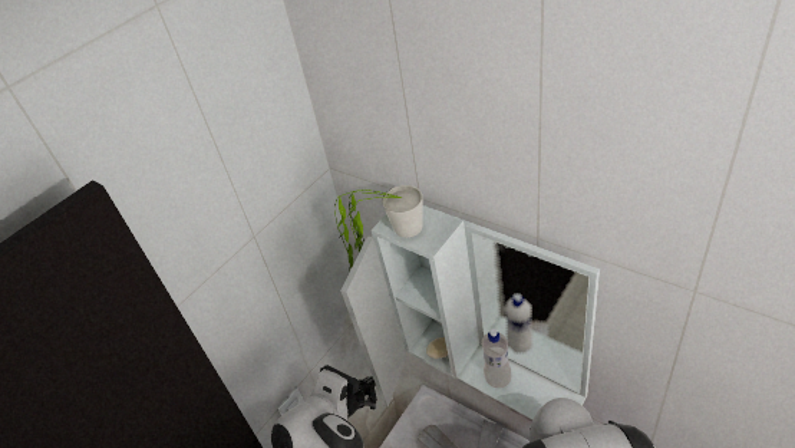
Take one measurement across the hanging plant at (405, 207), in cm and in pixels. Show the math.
Physical size ≈ 10.6 cm
Edge pixels: (394, 188), (420, 232)
Size in the image = √((420 - 394)² + (232 - 188)²) = 51 px
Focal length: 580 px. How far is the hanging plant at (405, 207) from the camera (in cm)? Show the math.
Distance = focal length × physical size / size in the image = 580 × 10.6 / 51 = 120.5 cm
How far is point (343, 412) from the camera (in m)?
1.235
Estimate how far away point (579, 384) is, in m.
1.313
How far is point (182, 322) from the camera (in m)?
1.020
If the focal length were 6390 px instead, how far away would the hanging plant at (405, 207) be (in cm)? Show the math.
Distance = focal length × physical size / size in the image = 6390 × 10.6 / 51 = 1328.1 cm
